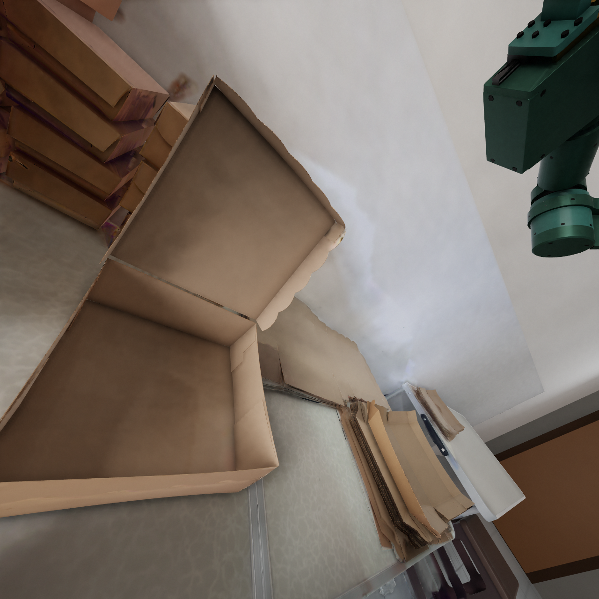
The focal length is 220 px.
What distance separates the small flattened box near <405, 543> from point <107, 252>?
As the crow flies, the small flattened box near <405, 543> to point <107, 252> is 60.6 cm.
Who is nearer to the camera, the small flattened box near <405, 543> or point <2, 145>?
The nearer to the camera, of the small flattened box near <405, 543> and point <2, 145>, is point <2, 145>.
Point <194, 179> — depth?
The depth of point <194, 179> is 23.8 cm.
whats closer to the camera point <497, 79> or point <305, 523>
For point <497, 79> versus point <305, 523>, closer to the camera is point <497, 79>.
Can you tell how far point <317, 233> is from the camera?
Point <317, 233> has a depth from the camera of 33.3 cm.
How much is the distance from point <305, 523> to point <2, 145>?
Point <305, 523> and point <2, 145> sit about 58.0 cm from each other.
Tell me the distance between point <497, 79> and point <317, 233>.
The vector from point <497, 79> to point <317, 233> has a length of 21.7 cm.
